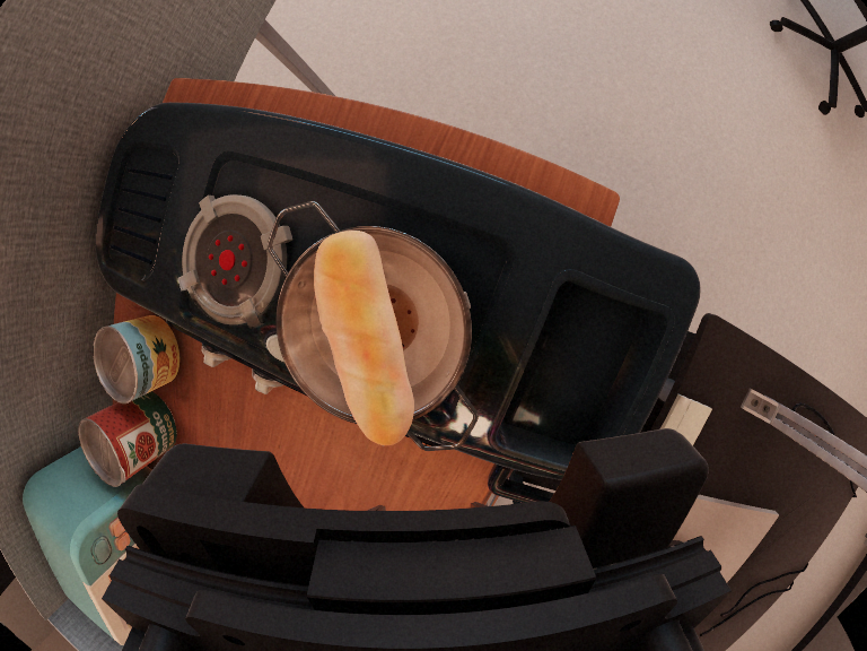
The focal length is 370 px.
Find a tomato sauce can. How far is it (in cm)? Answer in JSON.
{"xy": [127, 431], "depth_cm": 22.9}
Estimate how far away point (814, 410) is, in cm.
23.1
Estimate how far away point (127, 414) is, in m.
0.240
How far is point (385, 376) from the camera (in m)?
0.156
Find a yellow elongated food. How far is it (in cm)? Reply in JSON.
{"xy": [391, 408], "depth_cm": 15.7}
